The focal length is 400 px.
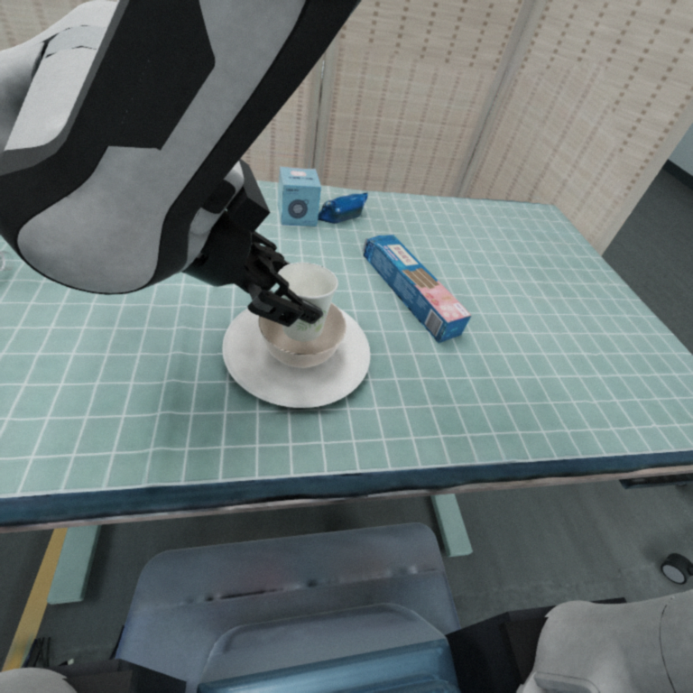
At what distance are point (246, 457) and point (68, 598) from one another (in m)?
0.832

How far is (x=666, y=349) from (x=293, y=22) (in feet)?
2.795

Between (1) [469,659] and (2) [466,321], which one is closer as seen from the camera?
(1) [469,659]

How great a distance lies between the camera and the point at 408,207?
923 millimetres

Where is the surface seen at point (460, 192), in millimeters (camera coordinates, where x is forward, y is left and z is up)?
(1311, -372, 501)

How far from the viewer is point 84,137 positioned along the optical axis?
0.543ft

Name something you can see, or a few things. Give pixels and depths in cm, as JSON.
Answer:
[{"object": "small light blue box", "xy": [296, 180], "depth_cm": 75.0}, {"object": "dark blue snack packet", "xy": [337, 214], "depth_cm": 81.5}]

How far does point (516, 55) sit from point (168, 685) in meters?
1.476

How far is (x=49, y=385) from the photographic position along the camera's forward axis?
0.484 meters

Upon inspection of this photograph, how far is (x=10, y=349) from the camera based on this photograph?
50.7 cm

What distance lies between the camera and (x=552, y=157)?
43.53 inches

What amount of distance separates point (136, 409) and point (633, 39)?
1245 millimetres

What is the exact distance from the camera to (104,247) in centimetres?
20.7

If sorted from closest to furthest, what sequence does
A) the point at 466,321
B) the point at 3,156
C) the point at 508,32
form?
the point at 3,156
the point at 466,321
the point at 508,32

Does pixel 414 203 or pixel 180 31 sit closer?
pixel 180 31

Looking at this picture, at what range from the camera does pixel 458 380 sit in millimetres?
600

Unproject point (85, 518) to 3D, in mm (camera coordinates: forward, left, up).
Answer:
(410, 266, -175)

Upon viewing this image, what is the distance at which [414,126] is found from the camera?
1.138 meters
